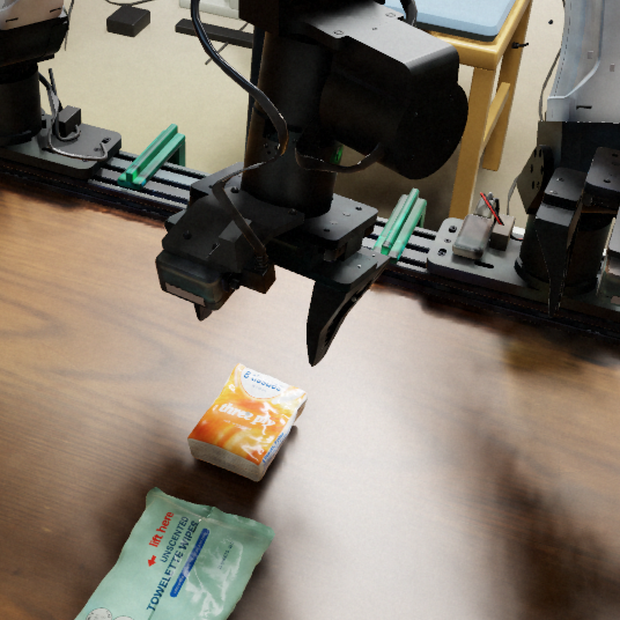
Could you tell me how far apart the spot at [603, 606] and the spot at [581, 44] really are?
37.5 cm
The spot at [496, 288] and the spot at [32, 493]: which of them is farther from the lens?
the spot at [496, 288]
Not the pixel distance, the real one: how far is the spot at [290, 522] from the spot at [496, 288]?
27.4 cm
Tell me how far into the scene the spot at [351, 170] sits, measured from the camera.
59.8 cm
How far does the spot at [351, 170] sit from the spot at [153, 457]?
27.2 cm
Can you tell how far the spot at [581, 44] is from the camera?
78.4 cm
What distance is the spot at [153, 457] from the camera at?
76.5 cm
